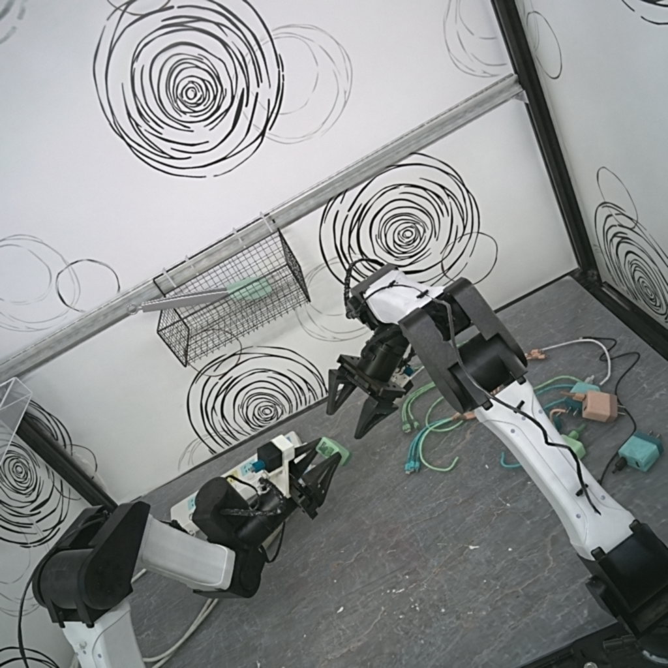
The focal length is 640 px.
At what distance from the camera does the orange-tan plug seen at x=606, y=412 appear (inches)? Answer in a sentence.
The camera sees the orange-tan plug seen at x=606, y=412 at a depth of 38.6in.
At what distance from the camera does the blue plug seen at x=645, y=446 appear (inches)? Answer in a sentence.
The camera sees the blue plug seen at x=645, y=446 at a depth of 35.6in.
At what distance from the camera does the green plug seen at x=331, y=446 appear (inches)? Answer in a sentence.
The camera sees the green plug seen at x=331, y=446 at a depth of 40.1in.
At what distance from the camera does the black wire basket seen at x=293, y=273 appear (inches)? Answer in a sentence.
The camera sees the black wire basket seen at x=293, y=273 at a depth of 43.5in.
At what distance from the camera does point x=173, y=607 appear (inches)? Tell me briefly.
The camera sees point x=173, y=607 at a depth of 45.0in.
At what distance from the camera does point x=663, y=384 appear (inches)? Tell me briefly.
The camera sees point x=663, y=384 at a depth of 39.6in.
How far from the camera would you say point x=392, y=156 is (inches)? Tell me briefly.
Judging by eye, point x=392, y=156 is 46.7in from the camera.
